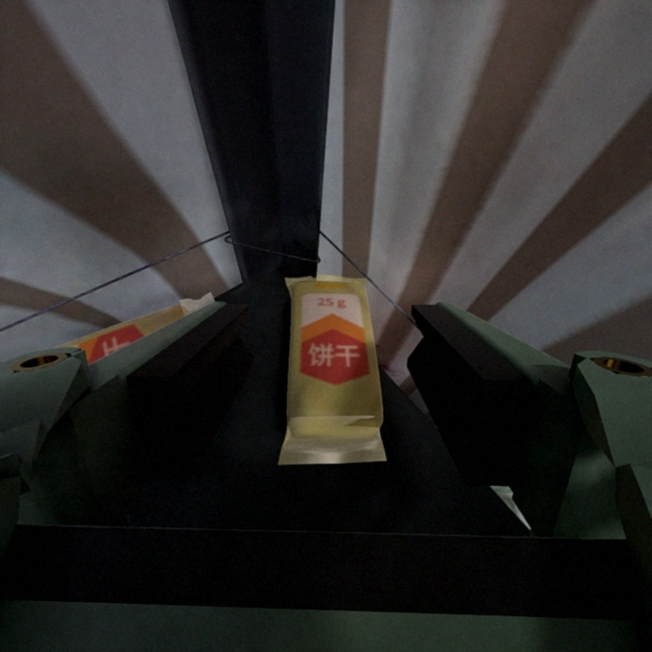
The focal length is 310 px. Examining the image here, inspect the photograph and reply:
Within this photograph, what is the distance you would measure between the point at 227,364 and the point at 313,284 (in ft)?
0.225

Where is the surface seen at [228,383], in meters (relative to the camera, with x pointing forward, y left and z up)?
(0.082, 0.026, -0.015)

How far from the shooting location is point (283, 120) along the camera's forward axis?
0.351 ft

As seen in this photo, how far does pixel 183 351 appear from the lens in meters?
0.061

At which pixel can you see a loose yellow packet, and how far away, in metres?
(323, 386), 0.120 metres

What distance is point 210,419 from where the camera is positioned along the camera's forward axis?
69 millimetres

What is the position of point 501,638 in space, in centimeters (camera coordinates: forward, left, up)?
(1.8, -1.0, -1.8)

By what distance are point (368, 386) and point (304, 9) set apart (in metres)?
0.114

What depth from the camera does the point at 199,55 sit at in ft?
0.281

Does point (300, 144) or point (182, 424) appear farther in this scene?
point (300, 144)

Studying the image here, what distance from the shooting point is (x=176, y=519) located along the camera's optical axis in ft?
0.384

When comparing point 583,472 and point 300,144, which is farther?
point 300,144

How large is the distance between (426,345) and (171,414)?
0.070 meters

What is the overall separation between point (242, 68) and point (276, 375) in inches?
4.53

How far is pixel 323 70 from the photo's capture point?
8.3 centimetres

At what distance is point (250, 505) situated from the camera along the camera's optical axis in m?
0.121

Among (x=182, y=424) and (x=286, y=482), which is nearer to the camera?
(x=182, y=424)

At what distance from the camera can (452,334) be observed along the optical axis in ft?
0.230
